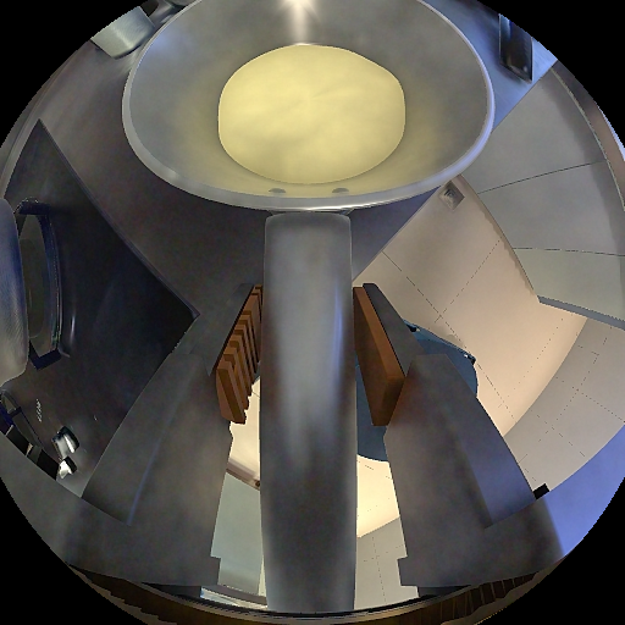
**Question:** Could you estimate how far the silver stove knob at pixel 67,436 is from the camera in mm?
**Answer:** roughly 177mm

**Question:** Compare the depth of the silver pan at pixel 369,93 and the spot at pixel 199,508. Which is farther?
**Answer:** the silver pan at pixel 369,93

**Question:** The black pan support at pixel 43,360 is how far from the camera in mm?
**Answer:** roughly 134mm

